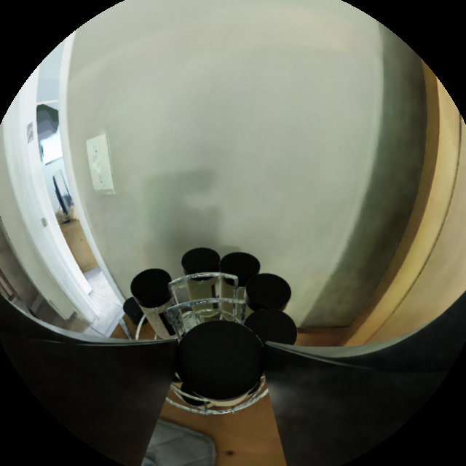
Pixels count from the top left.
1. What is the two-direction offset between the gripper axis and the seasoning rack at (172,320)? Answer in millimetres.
40 millimeters to the left, 17 millimeters down
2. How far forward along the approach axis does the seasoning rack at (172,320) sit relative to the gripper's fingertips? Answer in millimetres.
41 millimeters
